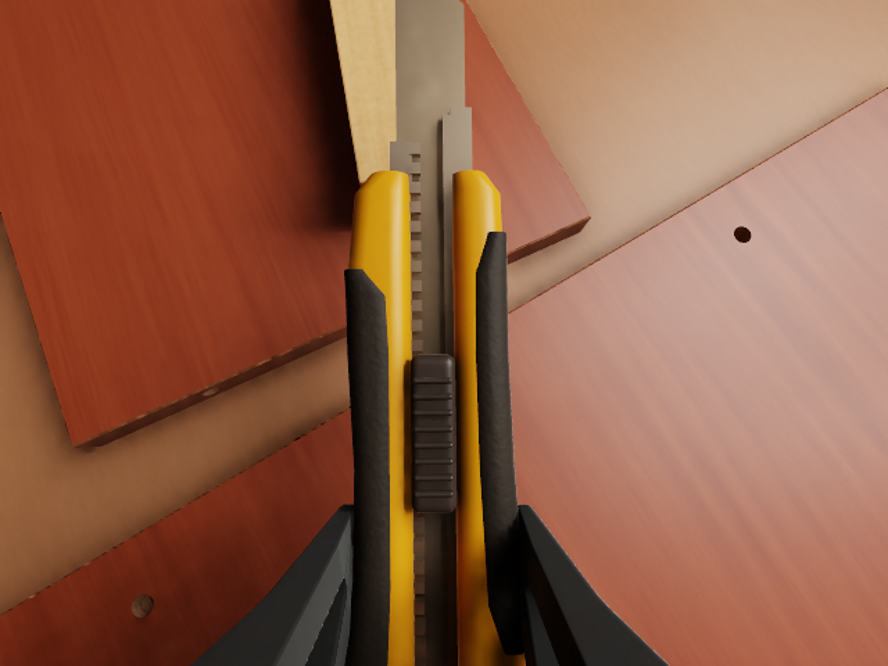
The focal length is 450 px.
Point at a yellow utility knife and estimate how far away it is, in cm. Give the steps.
Pixel: (412, 473)
Edges: (346, 333), (507, 333)
Span in the image = 507 - 346 = 161 px
Actual span ~ 3.5 cm
Distance from the camera = focal length * actual span / span in the image = 450 * 3.5 / 161 = 9.8 cm
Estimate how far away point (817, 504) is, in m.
0.181
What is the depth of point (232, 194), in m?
0.201
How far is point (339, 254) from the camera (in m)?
0.197
